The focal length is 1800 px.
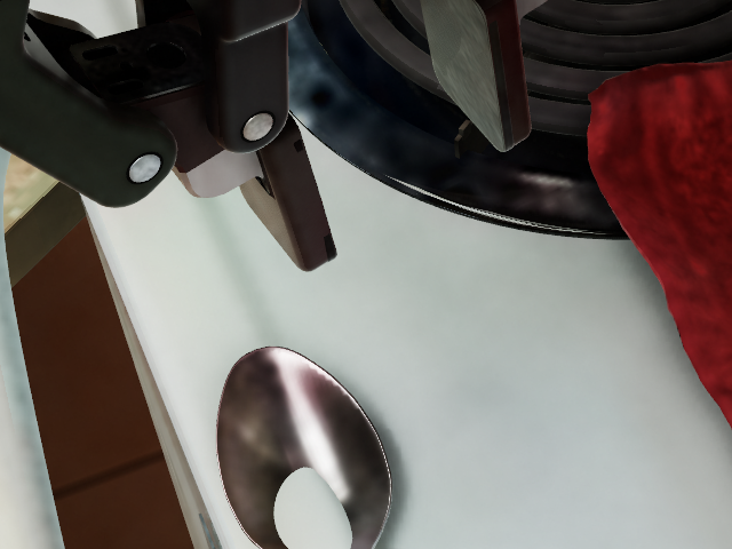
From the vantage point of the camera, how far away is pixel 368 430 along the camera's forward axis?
34.9cm

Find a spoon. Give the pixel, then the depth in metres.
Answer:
(257, 399), 0.355 metres

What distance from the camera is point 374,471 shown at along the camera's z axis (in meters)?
0.347

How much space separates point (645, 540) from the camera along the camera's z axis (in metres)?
0.341

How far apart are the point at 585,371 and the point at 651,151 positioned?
52mm

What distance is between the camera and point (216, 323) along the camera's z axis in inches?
14.80

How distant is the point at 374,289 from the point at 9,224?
11.18 inches

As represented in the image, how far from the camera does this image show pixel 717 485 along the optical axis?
1.139 feet

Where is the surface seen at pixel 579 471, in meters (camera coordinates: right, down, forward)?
(0.042, 0.039, 0.352)

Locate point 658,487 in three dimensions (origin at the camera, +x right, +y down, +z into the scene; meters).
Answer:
(0.057, 0.041, 0.348)

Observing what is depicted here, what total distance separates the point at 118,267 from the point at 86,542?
3.467ft

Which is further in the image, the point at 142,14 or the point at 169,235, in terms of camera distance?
the point at 169,235

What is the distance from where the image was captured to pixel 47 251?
66.2 cm

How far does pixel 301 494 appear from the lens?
34.8 centimetres

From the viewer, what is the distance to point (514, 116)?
0.296 metres

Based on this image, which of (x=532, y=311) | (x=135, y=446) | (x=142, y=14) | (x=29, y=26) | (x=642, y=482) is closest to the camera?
(x=29, y=26)

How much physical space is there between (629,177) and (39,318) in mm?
1225

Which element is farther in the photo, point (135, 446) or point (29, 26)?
point (135, 446)
